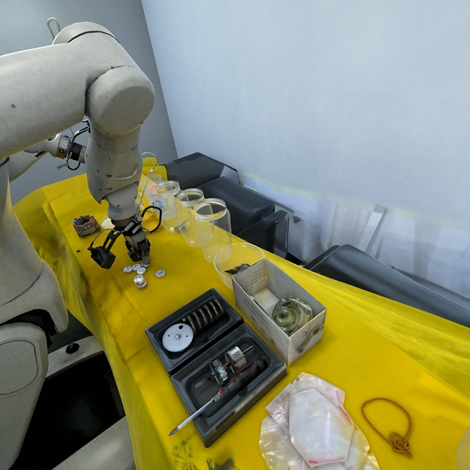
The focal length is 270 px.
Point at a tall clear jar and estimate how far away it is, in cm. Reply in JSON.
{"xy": [215, 225], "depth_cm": 69.2}
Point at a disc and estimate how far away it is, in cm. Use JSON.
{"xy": [180, 342], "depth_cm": 56.7}
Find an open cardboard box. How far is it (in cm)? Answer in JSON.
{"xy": [274, 283], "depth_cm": 64.6}
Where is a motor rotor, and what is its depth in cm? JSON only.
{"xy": [220, 374], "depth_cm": 50.3}
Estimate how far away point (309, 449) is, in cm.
41.1
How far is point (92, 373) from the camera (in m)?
1.070
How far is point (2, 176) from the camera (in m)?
0.454
